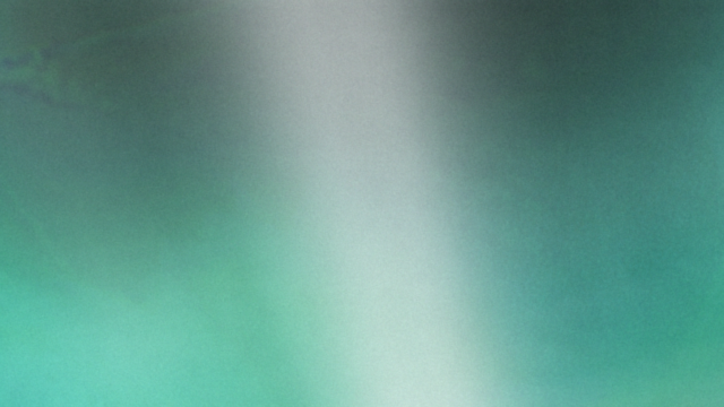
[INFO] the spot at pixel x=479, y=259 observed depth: 18 centimeters
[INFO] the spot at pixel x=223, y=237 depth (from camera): 17 centimeters
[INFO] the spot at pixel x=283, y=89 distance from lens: 16 centimeters
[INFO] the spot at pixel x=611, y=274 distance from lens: 18 centimeters
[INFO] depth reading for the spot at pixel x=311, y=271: 18 centimeters
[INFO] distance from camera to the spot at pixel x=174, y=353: 19 centimeters
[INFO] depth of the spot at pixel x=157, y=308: 18 centimeters
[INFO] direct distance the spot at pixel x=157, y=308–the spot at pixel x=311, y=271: 4 centimeters
